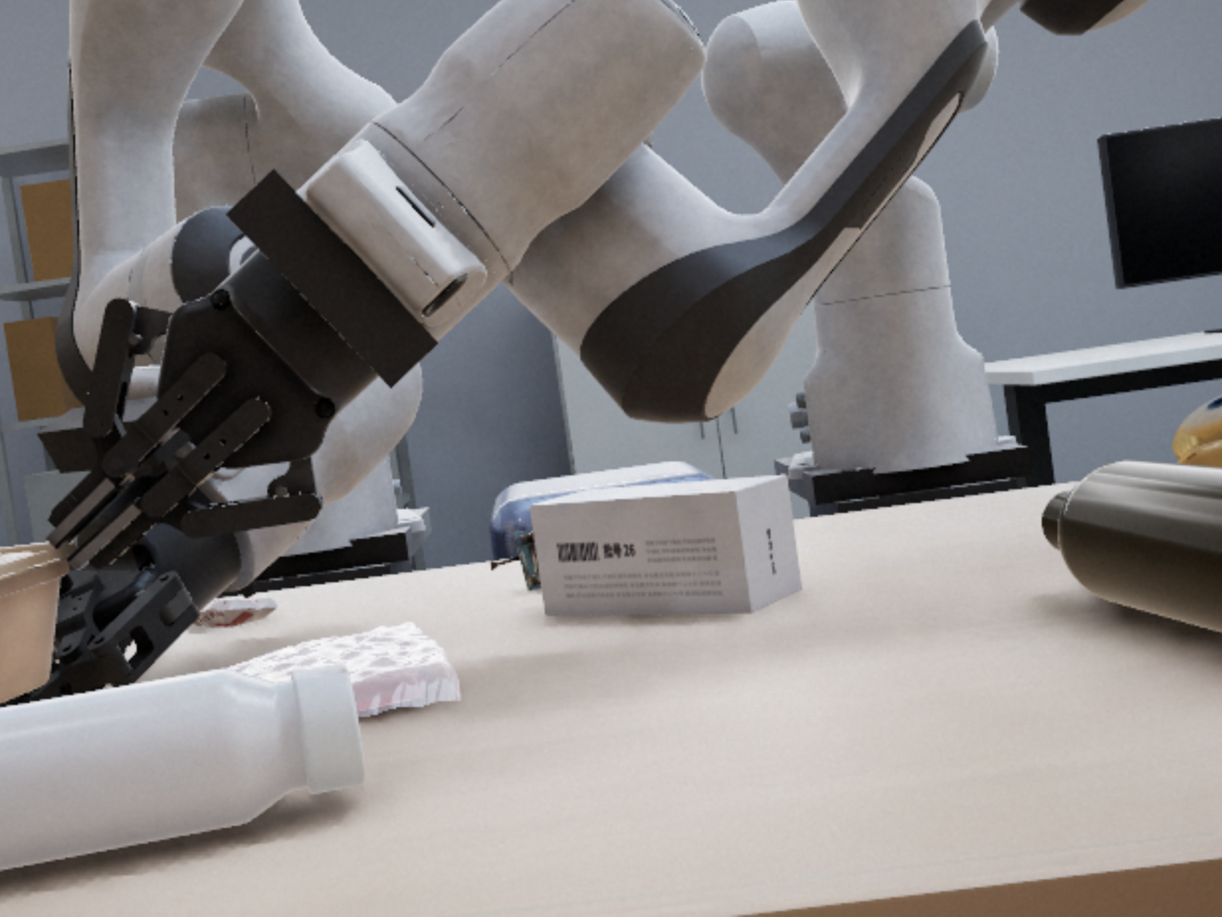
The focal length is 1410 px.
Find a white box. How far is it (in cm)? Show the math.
Position in the image: (632, 549)
Opposite edges: (536, 561), (796, 541)
Span in pixels = sqrt((796 - 536)^2 + (561 - 541)^2) = 261 px
True span: about 14.1 cm
Depth = focal length * true span / span in pixels = 1410 * 14.1 / 261 = 76.2 cm
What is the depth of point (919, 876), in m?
0.346
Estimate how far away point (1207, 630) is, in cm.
54.4
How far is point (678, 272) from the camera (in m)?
0.616
